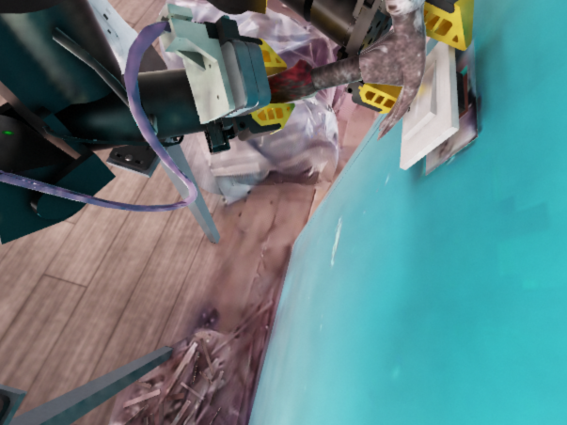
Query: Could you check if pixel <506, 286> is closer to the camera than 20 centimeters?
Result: yep
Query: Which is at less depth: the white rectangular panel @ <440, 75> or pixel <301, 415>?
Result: the white rectangular panel @ <440, 75>
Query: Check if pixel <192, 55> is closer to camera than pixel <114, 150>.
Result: yep
